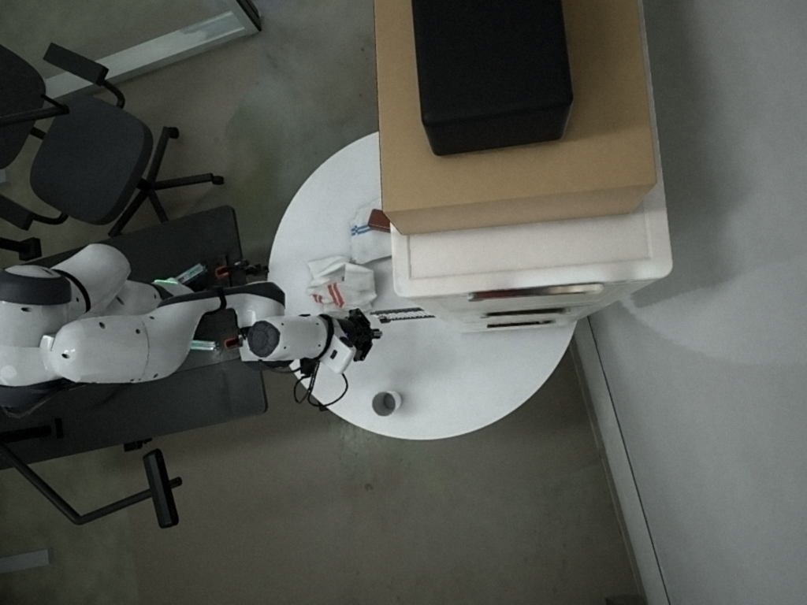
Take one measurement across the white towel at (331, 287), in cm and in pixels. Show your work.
True size ≈ 18.7 cm
Endpoints: (305, 290), (374, 283)
Apparent size = √((374 − 305)² + (290 − 283)²) = 69 px
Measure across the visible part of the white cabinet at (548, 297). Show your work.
True size ≈ 27.6 cm
Endpoints: (420, 307), (632, 292)
Apparent size = √((632 − 420)² + (307 − 292)²) = 213 px
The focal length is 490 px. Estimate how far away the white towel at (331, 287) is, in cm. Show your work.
Distance = focal length × true size / apparent size = 490 × 18.7 / 69 = 132.8 cm
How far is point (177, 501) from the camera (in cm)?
226.6
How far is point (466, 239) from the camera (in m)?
0.559
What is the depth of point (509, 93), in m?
0.387
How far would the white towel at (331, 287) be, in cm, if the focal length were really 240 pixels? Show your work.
Distance = focal length × true size / apparent size = 240 × 18.7 / 69 = 65.0 cm
